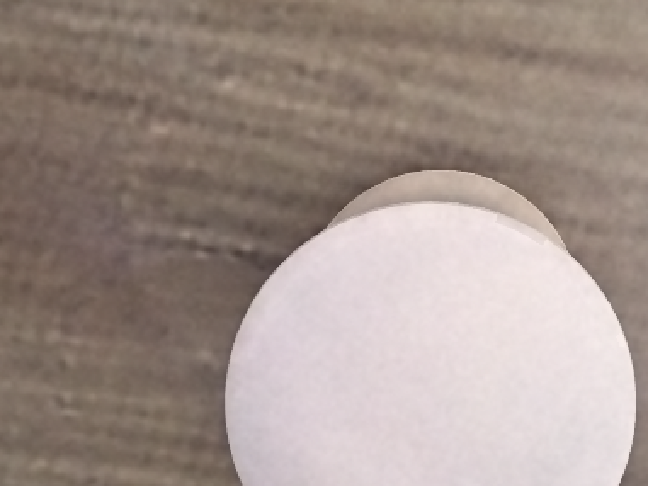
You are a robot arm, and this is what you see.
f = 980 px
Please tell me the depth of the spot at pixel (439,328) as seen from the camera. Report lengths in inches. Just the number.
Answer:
2.6
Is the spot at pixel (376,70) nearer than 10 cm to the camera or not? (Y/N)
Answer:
N.
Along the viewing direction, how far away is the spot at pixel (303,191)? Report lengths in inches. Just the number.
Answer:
6.3
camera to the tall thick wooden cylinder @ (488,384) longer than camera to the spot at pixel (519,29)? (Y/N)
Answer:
N.
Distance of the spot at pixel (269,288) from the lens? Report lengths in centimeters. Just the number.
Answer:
6.9
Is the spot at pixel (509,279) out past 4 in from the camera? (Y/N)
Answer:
N.
